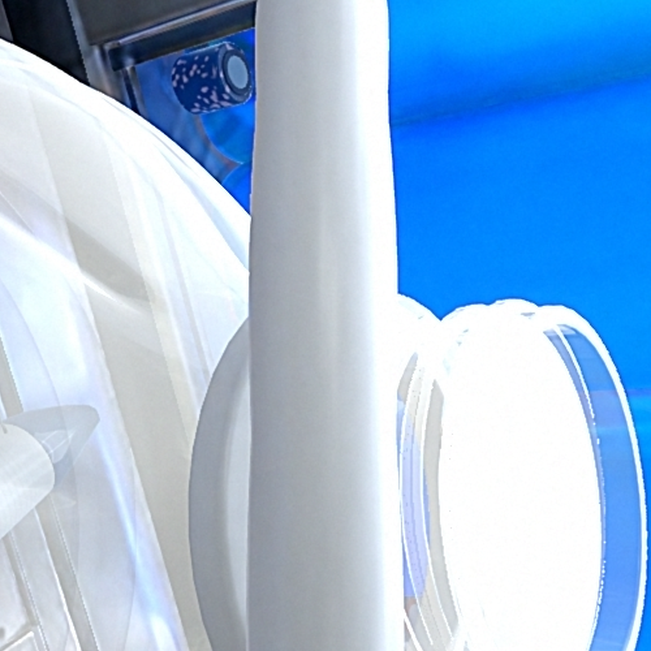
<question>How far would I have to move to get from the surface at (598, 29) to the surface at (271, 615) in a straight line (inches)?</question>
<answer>23.7</answer>
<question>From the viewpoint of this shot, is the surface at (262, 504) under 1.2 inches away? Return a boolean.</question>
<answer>False</answer>
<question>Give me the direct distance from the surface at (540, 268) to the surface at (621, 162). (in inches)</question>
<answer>3.0</answer>
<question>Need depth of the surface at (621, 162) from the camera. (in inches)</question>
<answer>23.7</answer>
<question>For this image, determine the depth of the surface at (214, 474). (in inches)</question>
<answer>4.5</answer>
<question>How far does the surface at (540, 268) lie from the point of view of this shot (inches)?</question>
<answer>25.3</answer>
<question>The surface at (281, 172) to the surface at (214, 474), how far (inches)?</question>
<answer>2.1</answer>
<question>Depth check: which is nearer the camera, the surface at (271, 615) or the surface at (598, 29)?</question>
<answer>surface at (271, 615)</answer>
